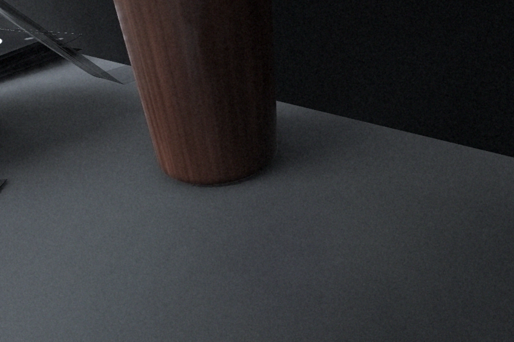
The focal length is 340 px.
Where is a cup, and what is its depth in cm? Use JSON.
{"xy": [179, 24], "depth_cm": 14.4}
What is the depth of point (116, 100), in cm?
30.8
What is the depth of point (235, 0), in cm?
14.7
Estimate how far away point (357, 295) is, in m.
0.132
